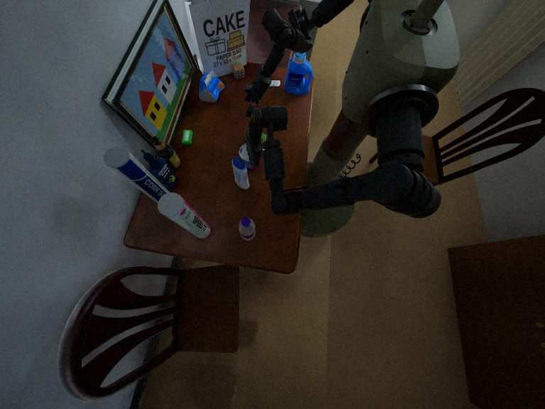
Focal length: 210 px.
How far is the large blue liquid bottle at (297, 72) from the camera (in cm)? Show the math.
Real size: about 14.3 cm
Edge pixels: (287, 70), (312, 76)
Size in the image = sqrt((312 - 287)^2 + (76 - 70)^2) = 26 px
Depth = focal length * real size / size in the image = 210 * 14.3 / 26 = 115.5 cm
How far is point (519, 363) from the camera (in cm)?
124.7
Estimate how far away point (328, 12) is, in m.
0.792
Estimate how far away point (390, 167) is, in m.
0.424
